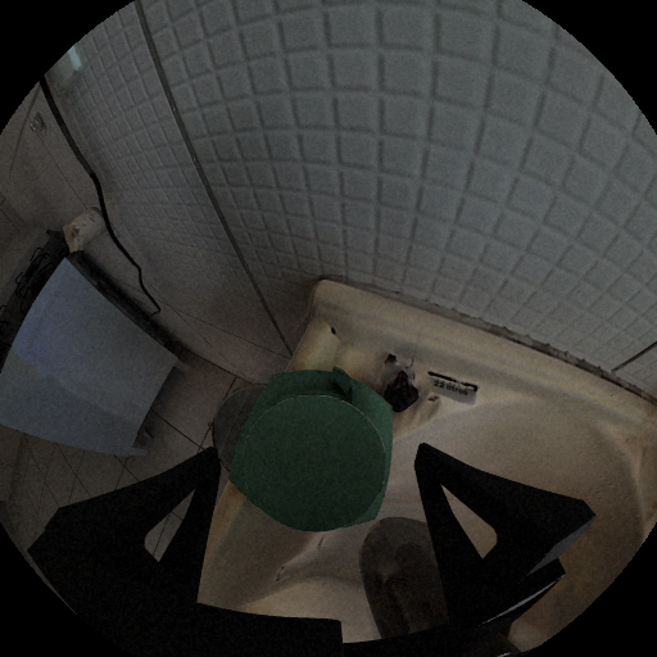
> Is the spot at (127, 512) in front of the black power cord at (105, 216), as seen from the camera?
Yes.
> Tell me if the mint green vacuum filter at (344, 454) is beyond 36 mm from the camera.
Yes.
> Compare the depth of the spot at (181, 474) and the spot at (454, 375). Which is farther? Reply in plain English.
My answer is the spot at (454, 375).
